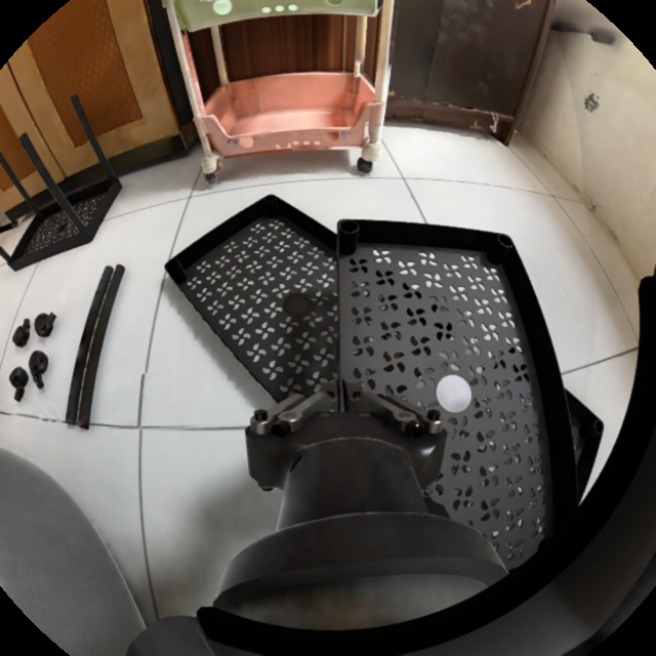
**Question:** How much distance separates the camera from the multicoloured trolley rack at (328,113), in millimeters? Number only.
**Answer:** 556

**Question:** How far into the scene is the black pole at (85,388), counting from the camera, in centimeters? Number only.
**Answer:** 30.0

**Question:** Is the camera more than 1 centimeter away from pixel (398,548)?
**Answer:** yes

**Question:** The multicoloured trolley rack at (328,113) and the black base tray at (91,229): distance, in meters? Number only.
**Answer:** 0.609

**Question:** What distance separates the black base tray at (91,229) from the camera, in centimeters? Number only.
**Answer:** 45.8

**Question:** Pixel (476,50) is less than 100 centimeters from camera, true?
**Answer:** yes

